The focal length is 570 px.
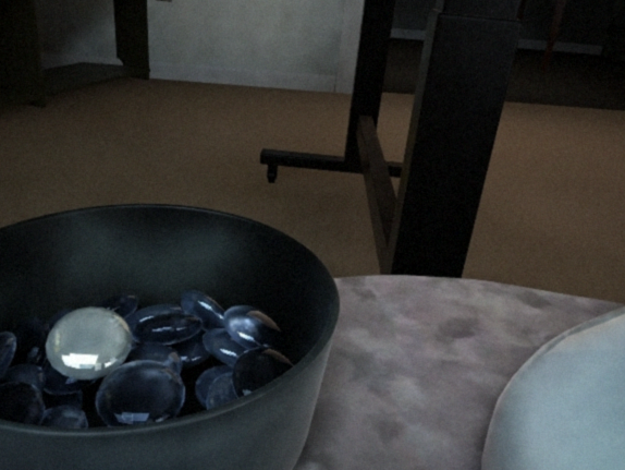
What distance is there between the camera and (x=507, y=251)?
153.4 centimetres

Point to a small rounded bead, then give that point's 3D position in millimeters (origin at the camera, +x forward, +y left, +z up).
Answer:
(85, 353), at (118, 48, -25)

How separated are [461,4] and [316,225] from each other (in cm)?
104.1

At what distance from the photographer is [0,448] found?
8.3 cm

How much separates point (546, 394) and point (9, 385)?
0.372 ft

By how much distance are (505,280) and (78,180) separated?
4.115 feet

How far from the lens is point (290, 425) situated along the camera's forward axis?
0.106 metres

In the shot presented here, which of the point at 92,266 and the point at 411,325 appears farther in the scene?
the point at 411,325

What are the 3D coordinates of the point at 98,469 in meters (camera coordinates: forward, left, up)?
(0.085, 0.033, -0.036)

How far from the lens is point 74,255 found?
0.151m

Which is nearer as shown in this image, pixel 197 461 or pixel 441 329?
pixel 197 461

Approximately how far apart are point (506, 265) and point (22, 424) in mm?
1479

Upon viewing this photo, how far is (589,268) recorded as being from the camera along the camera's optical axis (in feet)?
4.868

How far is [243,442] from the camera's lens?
0.313ft

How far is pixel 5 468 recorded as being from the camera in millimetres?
86

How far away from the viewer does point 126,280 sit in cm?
16.1

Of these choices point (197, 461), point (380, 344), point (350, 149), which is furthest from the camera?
point (350, 149)

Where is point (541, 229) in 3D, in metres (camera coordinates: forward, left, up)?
(1.690, -0.677, 0.016)
